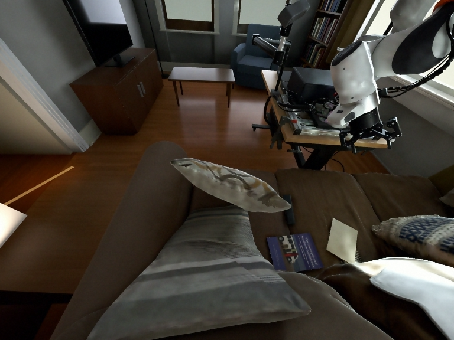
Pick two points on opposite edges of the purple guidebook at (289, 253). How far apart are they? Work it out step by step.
Physical size ≈ 23.2 cm
Edge pixels: (270, 256), (316, 249)
Size in pixels = √((316 - 270)² + (256 - 249)²) = 47 px
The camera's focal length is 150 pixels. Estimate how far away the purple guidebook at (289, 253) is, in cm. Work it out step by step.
Distance = focal length · physical size / size in pixels = 150 · 23.2 / 47 = 74.0 cm
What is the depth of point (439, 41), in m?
0.308
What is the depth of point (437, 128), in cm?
139.1
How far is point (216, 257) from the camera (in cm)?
44.9
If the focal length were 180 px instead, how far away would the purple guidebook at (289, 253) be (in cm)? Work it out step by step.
Distance = focal length · physical size / size in pixels = 180 · 23.2 / 47 = 88.9 cm
